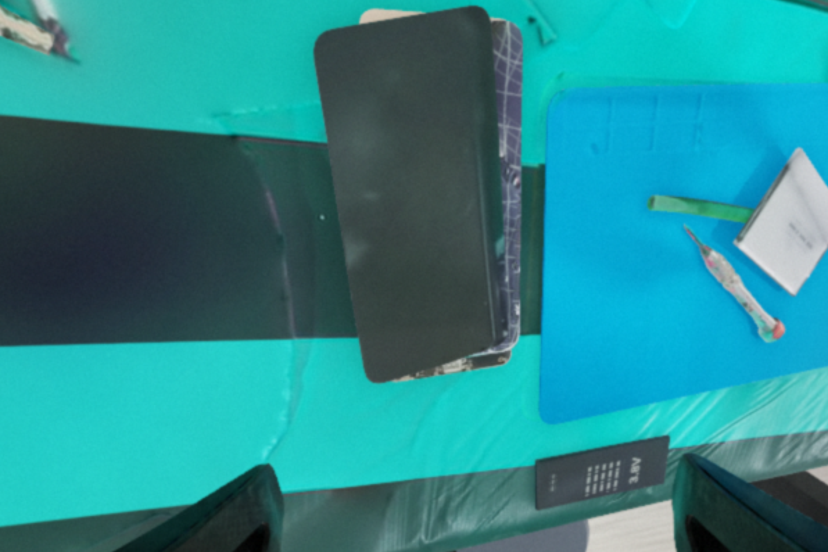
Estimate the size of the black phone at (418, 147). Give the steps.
Physical size ≈ 15.1 cm
Edge pixels: (398, 18), (453, 361)
Apparent size = sqrt((453 - 398)^2 + (361 - 18)^2) = 347 px
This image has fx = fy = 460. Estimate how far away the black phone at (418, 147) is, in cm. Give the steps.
Distance from the camera = focal length * physical size / apparent size = 460 * 15.1 / 347 = 20.0 cm
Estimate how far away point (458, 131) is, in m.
0.20
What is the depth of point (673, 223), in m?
0.27
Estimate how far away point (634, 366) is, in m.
0.30
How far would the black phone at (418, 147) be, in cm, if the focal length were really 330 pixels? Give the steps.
Distance from the camera = focal length * physical size / apparent size = 330 * 15.1 / 347 = 14.4 cm
